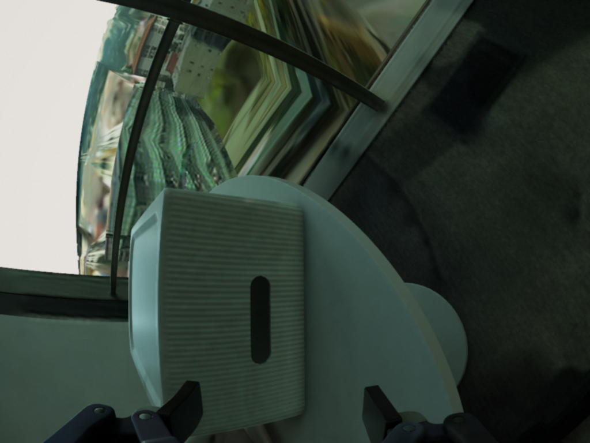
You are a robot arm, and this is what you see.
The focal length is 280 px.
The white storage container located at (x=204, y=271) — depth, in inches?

10.4 in

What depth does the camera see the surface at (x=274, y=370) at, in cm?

28.9 cm

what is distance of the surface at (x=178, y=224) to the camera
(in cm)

25.5 cm

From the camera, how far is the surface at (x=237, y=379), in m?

0.262 m

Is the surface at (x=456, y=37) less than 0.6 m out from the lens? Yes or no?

No

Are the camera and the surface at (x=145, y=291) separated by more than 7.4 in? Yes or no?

Yes

